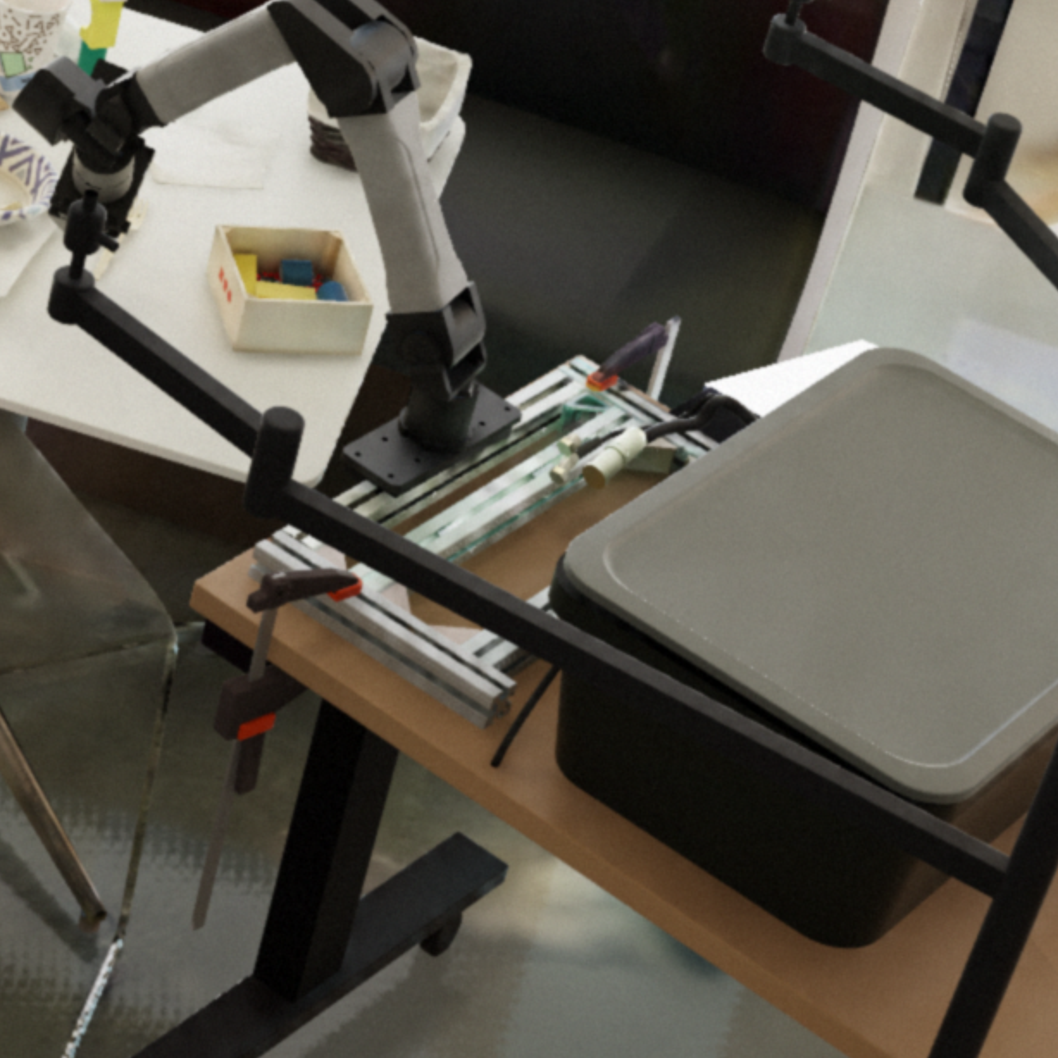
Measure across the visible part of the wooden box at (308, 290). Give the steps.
Actual size ≈ 16.4 cm
Opposite edges: (210, 287), (368, 292)
Size in the image = √((368 − 210)² + (292 − 287)²) = 158 px
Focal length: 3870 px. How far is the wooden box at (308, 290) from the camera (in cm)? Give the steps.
Distance from the camera = focal length × actual size / size in the image = 3870 × 16.4 / 158 = 401.7 cm
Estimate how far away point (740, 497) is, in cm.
336.5
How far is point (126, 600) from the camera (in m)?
3.878
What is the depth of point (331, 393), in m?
3.761
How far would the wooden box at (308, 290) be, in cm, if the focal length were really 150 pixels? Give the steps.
Distance from the camera = focal length × actual size / size in the image = 150 × 16.4 / 158 = 15.6 cm
